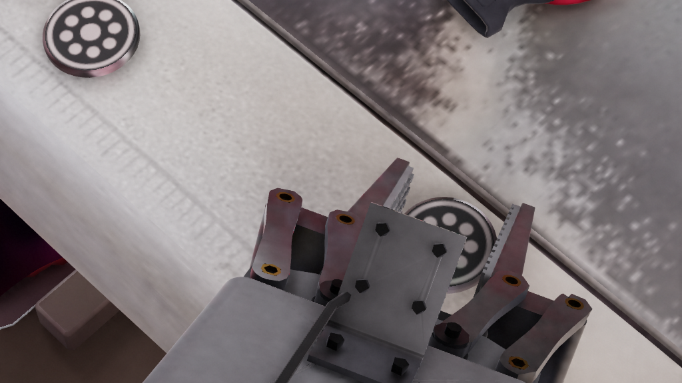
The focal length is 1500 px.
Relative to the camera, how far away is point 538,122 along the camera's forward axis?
0.574 meters

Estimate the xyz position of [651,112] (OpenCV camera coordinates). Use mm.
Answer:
(120, -31, 579)

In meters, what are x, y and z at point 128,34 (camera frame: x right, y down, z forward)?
(-0.082, -0.061, 0.580)

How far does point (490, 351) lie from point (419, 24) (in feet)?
0.657

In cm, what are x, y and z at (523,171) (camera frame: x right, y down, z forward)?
(6.9, -0.7, 56.3)

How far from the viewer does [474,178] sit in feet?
1.840

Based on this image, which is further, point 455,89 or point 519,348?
point 455,89

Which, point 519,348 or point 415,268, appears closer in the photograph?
point 415,268

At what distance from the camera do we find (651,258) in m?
0.547

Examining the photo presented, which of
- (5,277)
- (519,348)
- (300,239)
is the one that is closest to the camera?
(519,348)

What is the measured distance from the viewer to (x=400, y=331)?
1.299 feet

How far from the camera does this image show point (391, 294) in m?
0.396

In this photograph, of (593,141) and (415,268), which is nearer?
(415,268)

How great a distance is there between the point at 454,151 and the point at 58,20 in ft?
0.533

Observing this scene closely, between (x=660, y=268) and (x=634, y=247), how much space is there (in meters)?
0.012

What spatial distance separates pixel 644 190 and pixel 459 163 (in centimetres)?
7.0

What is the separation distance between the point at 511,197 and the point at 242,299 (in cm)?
17.9

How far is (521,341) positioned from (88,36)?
236 millimetres

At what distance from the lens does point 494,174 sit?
562 mm

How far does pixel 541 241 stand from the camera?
55.0 centimetres

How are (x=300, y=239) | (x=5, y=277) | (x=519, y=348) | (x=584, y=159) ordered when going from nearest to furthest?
1. (x=519, y=348)
2. (x=300, y=239)
3. (x=584, y=159)
4. (x=5, y=277)

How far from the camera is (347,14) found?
595 mm

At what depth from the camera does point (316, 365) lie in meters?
0.387
